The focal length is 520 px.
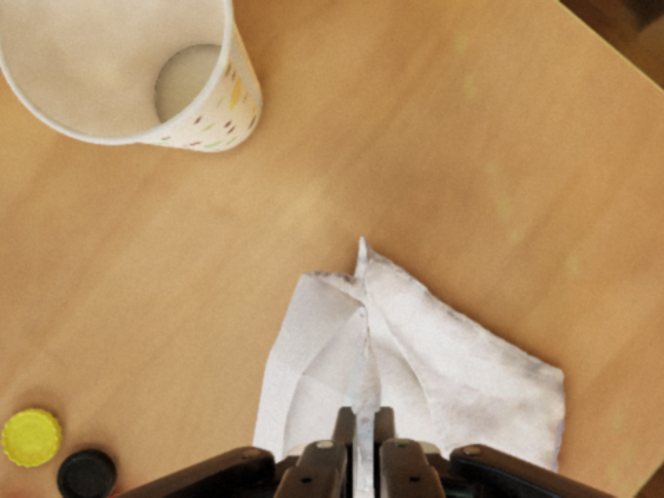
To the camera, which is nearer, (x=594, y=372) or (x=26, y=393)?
(x=594, y=372)

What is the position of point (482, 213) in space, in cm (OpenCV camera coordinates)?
(8.6, -2.0, 29.3)

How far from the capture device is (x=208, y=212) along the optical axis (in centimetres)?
30.6

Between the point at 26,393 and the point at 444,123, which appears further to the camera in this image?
the point at 26,393

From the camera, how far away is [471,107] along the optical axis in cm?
29.3

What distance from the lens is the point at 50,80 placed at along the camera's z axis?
22.0cm

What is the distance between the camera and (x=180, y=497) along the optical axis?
0.385 ft

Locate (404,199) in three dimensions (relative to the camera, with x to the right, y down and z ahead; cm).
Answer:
(4.2, -2.8, 29.6)

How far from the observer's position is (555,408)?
28.2 centimetres

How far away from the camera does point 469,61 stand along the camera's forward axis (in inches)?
11.52

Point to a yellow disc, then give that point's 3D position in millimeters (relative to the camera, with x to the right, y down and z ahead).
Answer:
[28,428], at (-170, 101, 311)

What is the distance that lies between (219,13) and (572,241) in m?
0.221

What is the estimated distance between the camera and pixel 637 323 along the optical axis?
28.5 cm

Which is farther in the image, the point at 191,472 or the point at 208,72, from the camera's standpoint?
the point at 208,72

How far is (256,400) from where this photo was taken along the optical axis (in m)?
0.304

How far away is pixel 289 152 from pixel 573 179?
163 mm

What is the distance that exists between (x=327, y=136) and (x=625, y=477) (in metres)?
0.260

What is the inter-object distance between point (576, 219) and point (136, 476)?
0.292 meters

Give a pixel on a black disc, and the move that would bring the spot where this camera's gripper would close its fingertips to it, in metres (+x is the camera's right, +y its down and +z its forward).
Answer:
(89, 483), offset (-0.149, 0.066, 0.124)
